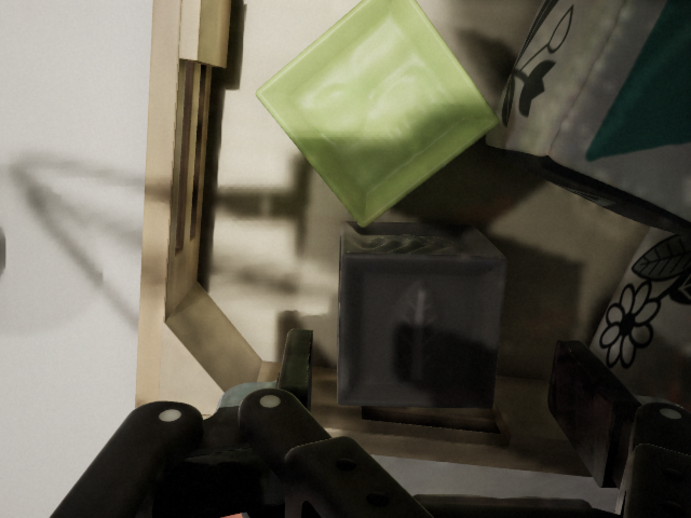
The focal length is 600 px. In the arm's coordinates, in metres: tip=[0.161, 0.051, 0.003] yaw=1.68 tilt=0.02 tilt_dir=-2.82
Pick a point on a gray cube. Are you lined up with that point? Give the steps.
Gray cube: pixel (421, 292)
Spot straight below the gripper: (415, 321)
Offset right in the picture ~ 0.002 m
Offset up in the picture ~ 0.010 m
Picture right, in the arm's axes = (cos(yaw), sin(yaw)) = (cos(1.68), sin(1.68)) = (-0.109, 0.994)
Picture up, in the arm's axes = (-sin(yaw), cos(yaw)) = (-0.994, -0.109)
Move = offset right * picture right + offset up * picture up = 0.002 * (-0.109, 0.994) + 0.010 * (-0.994, -0.109) = (-0.010, 0.001) m
New position = tip + move = (0.161, 0.051) + (-0.010, 0.001) = (0.151, 0.052) m
Distance to move = sqrt((-0.010)**2 + 0.001**2) = 0.010 m
Lined up (within 0.02 m)? 0.010 < 0.02, so yes
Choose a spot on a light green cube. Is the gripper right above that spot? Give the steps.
Light green cube: pixel (368, 110)
Spot straight below the gripper: (415, 321)
Offset right in the picture ~ -0.019 m
Offset up in the picture ~ 0.067 m
Picture right, in the arm's axes = (cos(yaw), sin(yaw)) = (cos(1.68), sin(1.68)) = (-0.109, 0.994)
Picture up, in the arm's axes = (-sin(yaw), cos(yaw)) = (-0.994, -0.109)
Move = offset right * picture right + offset up * picture up = -0.019 * (-0.109, 0.994) + 0.067 * (-0.994, -0.109) = (-0.065, -0.026) m
New position = tip + move = (0.161, 0.051) + (-0.065, -0.026) = (0.096, 0.025) m
Distance to move = sqrt((-0.065)**2 + (-0.026)**2) = 0.070 m
Lined up (within 0.02 m)? 0.070 >= 0.02, so no
